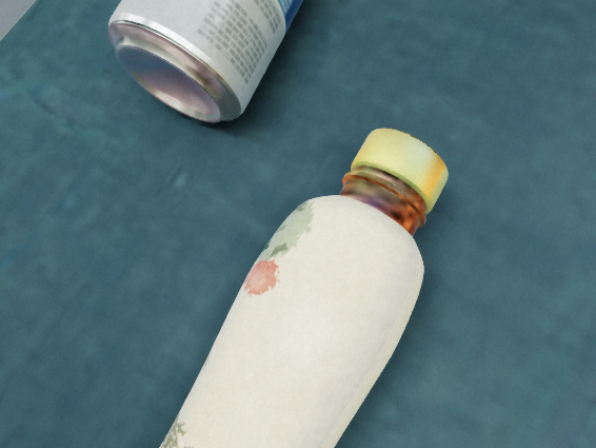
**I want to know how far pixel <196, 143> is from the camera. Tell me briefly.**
25.8 cm or so.

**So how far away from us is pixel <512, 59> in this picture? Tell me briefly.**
Close to 23.0 cm.

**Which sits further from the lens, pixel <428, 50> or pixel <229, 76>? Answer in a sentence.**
I think pixel <428, 50>.

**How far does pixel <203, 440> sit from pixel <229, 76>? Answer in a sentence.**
I get 15.2 cm.

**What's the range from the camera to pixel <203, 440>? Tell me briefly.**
About 14.0 cm from the camera.

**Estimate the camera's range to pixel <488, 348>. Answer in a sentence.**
It's roughly 18.0 cm from the lens.

